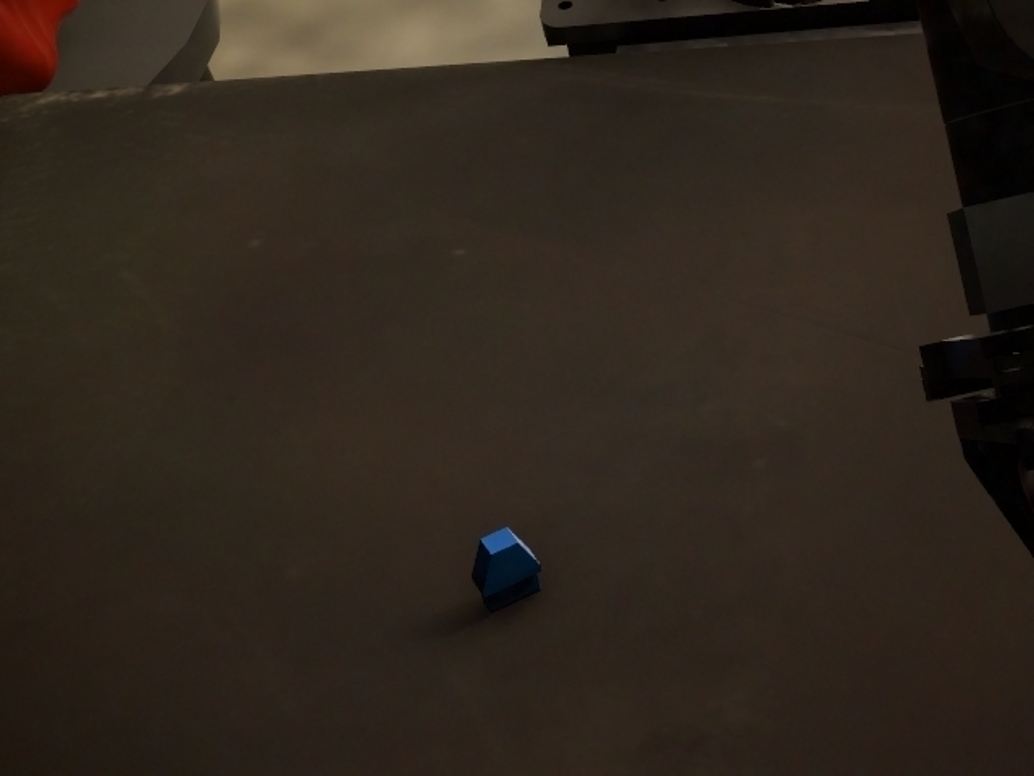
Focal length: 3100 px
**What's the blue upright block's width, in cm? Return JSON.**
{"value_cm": 2.1}

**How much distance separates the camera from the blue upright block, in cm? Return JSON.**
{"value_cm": 99.8}

